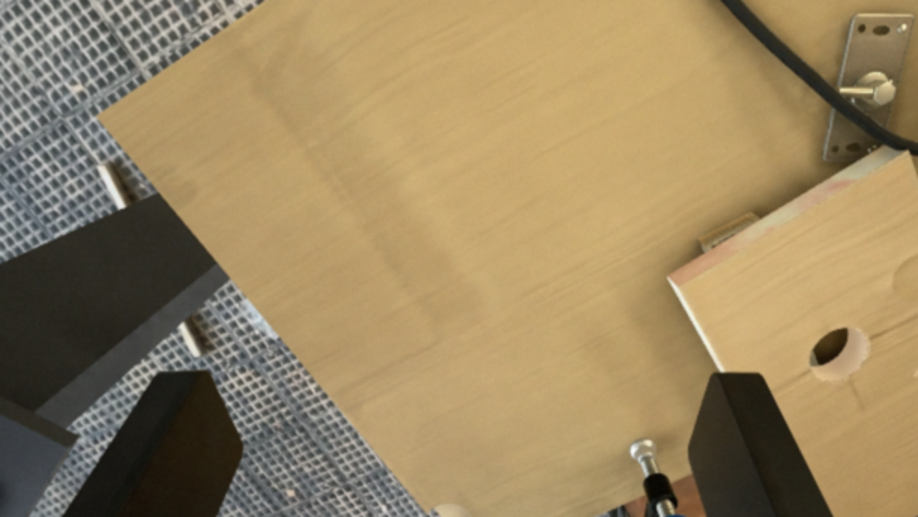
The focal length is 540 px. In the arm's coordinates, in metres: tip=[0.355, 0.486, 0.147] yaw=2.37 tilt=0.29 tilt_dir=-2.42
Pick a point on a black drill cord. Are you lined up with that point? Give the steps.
Black drill cord: pixel (831, 98)
Spot straight below the gripper: (480, 140)
Offset right in the picture: about 0.188 m
Offset up in the picture: about 0.026 m
Picture right, in the arm's axes = (cos(yaw), sin(yaw)) = (cos(2.37), sin(2.37)) = (-0.717, 0.697)
Picture up, in the arm's axes = (-sin(yaw), cos(yaw)) = (-0.697, -0.717)
Move = offset right * picture right + offset up * picture up = 0.188 * (-0.717, 0.697) + 0.026 * (-0.697, -0.717) = (-0.153, 0.112) m
Target = tip + move = (0.355, 0.486) + (-0.153, 0.112) = (0.202, 0.598) m
Distance to move = sqrt((-0.153)^2 + 0.112^2) = 0.190 m
Lined up (within 0.02 m)? 0.190 >= 0.02, so no
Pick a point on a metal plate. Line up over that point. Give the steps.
Metal plate: pixel (858, 74)
Spot straight below the gripper: (480, 140)
Offset right in the picture: about 0.212 m
Offset up in the picture: about 0.037 m
Picture right, in the arm's axes = (cos(yaw), sin(yaw)) = (cos(2.37), sin(2.37)) = (-0.717, 0.697)
Picture up, in the arm's axes = (-sin(yaw), cos(yaw)) = (-0.697, -0.717)
Move = offset right * picture right + offset up * picture up = 0.212 * (-0.717, 0.697) + 0.037 * (-0.697, -0.717) = (-0.178, 0.121) m
Target = tip + move = (0.355, 0.486) + (-0.178, 0.121) = (0.177, 0.607) m
Distance to move = sqrt((-0.178)^2 + 0.121^2) = 0.215 m
Lined up before moving (within 0.02 m)? 0.215 >= 0.02, so no
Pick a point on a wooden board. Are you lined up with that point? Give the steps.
Wooden board: pixel (891, 400)
Spot straight below the gripper: (480, 140)
Offset right in the picture: about 0.262 m
Offset up in the picture: about -0.162 m
Picture right, in the arm's axes = (cos(yaw), sin(yaw)) = (cos(2.37), sin(2.37)) = (-0.717, 0.697)
Picture up, in the arm's axes = (-sin(yaw), cos(yaw)) = (-0.697, -0.717)
Move = offset right * picture right + offset up * picture up = 0.262 * (-0.717, 0.697) + (-0.162) * (-0.697, -0.717) = (-0.075, 0.299) m
Target = tip + move = (0.355, 0.486) + (-0.075, 0.299) = (0.280, 0.785) m
Distance to move = sqrt((-0.075)^2 + 0.299^2) = 0.308 m
Lined up (within 0.02 m)? 0.308 >= 0.02, so no
